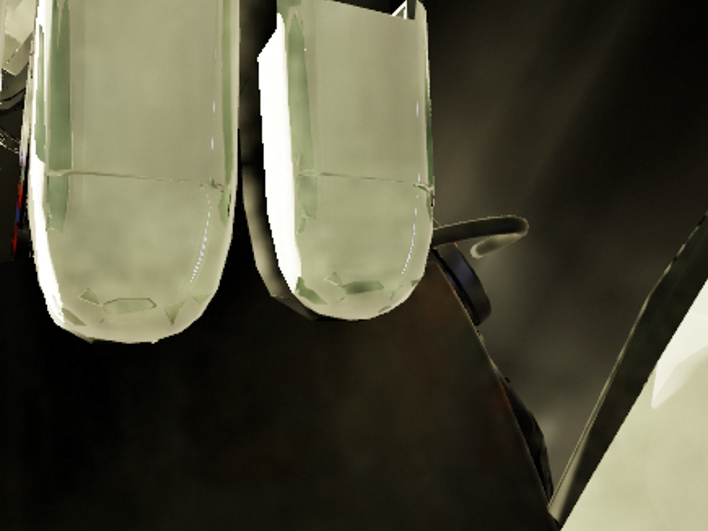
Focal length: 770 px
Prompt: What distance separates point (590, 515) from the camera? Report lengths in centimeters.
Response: approximately 5.5 cm

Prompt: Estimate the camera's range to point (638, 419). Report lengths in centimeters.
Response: approximately 5.3 cm

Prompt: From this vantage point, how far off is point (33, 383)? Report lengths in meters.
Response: approximately 0.083 m

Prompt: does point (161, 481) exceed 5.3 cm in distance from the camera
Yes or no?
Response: yes

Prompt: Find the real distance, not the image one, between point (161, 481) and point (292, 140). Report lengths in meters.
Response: approximately 0.038 m

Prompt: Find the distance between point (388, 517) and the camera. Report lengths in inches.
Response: approximately 3.4 in

